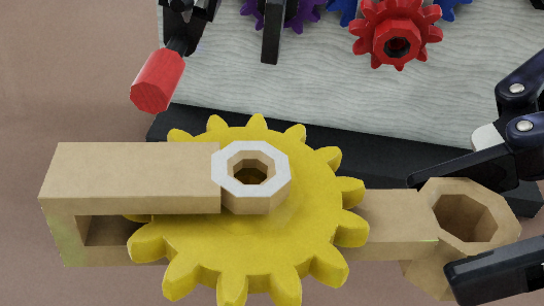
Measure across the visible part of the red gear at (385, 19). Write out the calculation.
Physical span ≈ 5.5 cm
Edge pixels: (361, 0), (427, 53)
Span in the image = √((427 − 361)² + (53 − 0)²) = 85 px
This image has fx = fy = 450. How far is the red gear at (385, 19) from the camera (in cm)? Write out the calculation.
Depth = focal length × physical span / span in the image = 450 × 5.5 / 85 = 29.1 cm
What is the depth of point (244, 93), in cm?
39.6
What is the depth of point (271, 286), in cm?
12.0
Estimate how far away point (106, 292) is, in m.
0.296
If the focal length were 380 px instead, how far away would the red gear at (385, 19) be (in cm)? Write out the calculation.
Depth = focal length × physical span / span in the image = 380 × 5.5 / 85 = 24.6 cm
